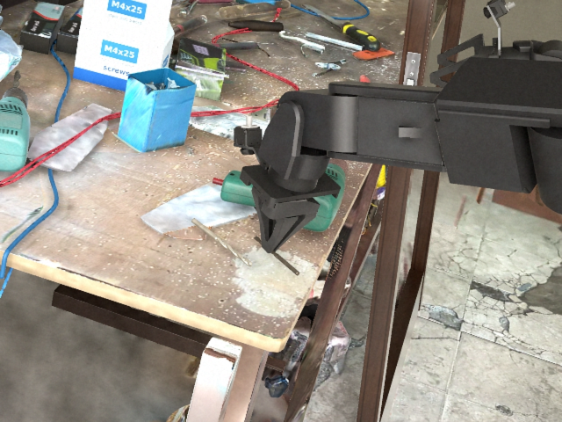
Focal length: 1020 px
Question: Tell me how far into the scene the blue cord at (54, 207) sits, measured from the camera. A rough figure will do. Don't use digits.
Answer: one hundred nineteen centimetres

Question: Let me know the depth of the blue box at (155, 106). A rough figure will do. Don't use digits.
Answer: one hundred thirty-five centimetres

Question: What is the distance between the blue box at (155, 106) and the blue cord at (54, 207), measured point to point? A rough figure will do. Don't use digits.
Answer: twenty-three centimetres

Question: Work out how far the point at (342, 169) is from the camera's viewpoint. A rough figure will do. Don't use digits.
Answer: one hundred thirty-seven centimetres

